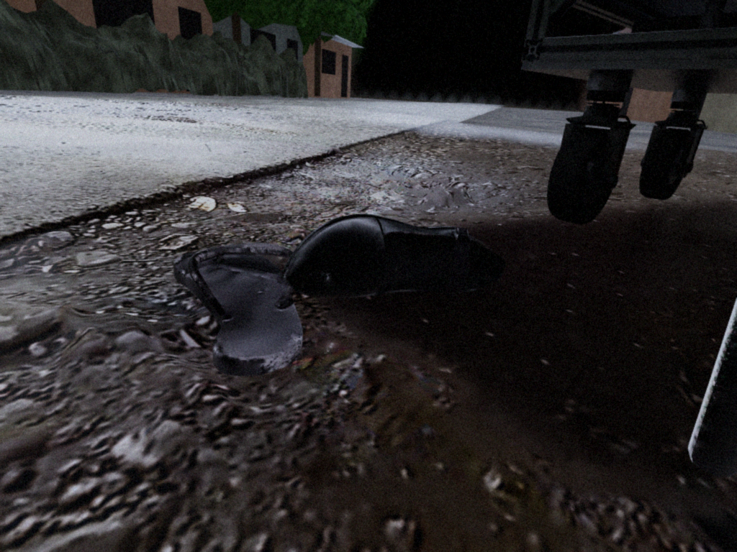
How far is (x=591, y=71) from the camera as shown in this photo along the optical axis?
0.585 metres

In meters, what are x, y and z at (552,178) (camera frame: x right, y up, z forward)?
(0.277, 0.147, 0.642)

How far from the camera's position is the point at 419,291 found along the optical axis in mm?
451

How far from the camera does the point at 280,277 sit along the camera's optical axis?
432 mm

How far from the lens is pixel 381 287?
0.455 m

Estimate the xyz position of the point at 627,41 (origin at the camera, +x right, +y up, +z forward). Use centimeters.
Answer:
(31.4, 28.5, 51.7)

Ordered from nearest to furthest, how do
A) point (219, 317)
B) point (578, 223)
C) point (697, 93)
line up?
point (219, 317), point (578, 223), point (697, 93)

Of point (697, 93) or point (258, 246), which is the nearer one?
point (258, 246)

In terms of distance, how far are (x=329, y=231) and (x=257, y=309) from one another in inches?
3.64

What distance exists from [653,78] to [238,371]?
2.347ft

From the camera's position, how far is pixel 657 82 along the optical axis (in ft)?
2.301

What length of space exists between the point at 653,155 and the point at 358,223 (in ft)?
2.572

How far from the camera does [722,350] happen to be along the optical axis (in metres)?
0.212

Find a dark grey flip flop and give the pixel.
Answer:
(247, 321)

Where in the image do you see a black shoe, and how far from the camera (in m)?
(442, 265), 0.479 m

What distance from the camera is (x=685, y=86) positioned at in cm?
75.9

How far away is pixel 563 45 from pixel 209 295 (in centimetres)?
56.6

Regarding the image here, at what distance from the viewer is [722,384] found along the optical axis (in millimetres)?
211

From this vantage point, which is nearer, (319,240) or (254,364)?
(254,364)
